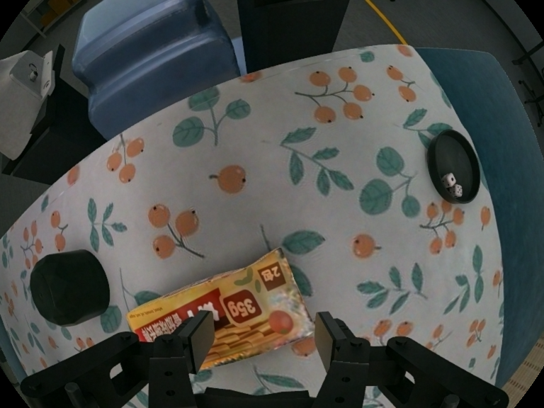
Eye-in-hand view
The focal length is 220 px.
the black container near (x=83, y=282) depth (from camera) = 13.6 centimetres
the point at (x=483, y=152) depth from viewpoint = 19.2 centimetres
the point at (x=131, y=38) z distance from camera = 19.5 centimetres
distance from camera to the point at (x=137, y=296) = 17.0 centimetres
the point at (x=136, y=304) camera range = 16.9 centimetres
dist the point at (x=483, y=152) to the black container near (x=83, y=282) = 48.3 centimetres
